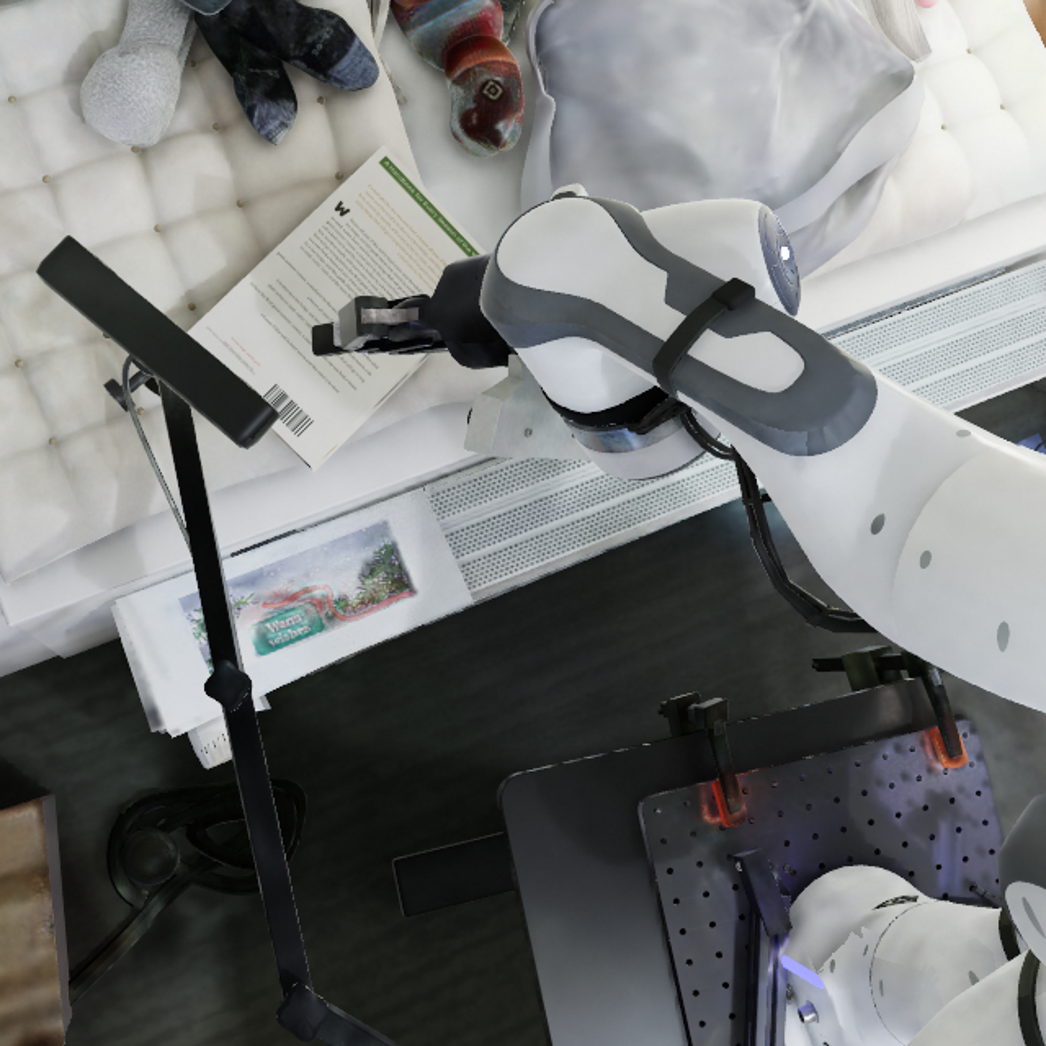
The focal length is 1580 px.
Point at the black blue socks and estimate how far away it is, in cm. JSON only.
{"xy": [257, 75], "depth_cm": 121.4}
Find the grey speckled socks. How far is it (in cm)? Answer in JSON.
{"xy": [120, 100], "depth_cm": 116.1}
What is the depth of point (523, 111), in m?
1.347
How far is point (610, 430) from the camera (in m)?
0.898
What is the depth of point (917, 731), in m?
1.344
